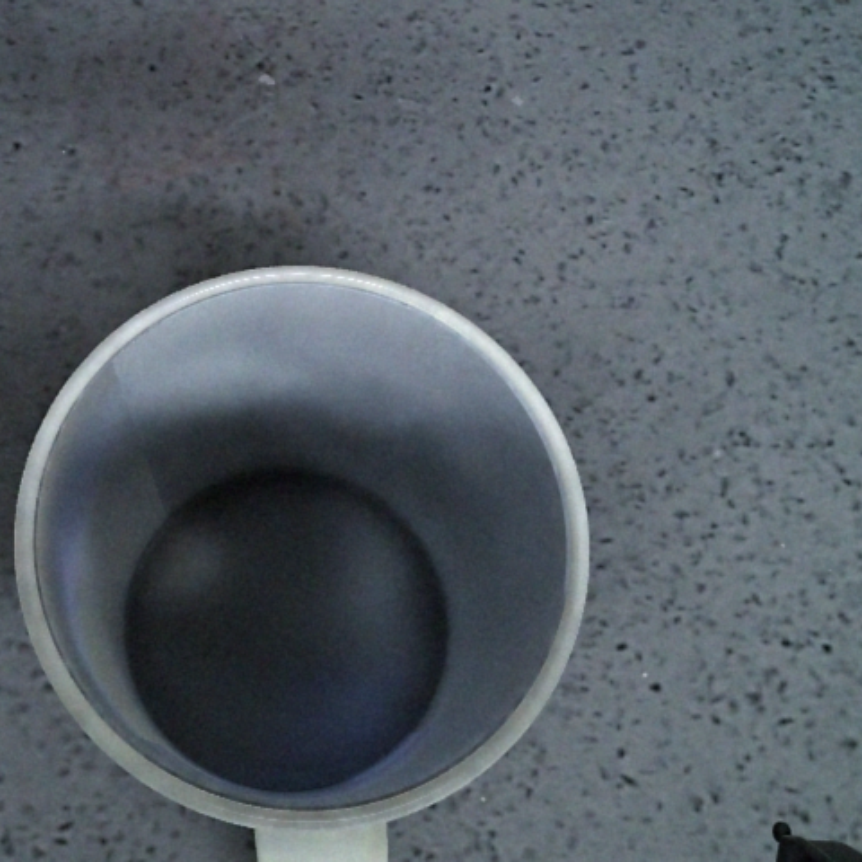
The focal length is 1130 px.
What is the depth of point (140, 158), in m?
0.29
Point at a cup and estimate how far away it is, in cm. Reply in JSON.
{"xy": [219, 509], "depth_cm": 25.5}
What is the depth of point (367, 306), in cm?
17.5
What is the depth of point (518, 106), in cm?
29.5
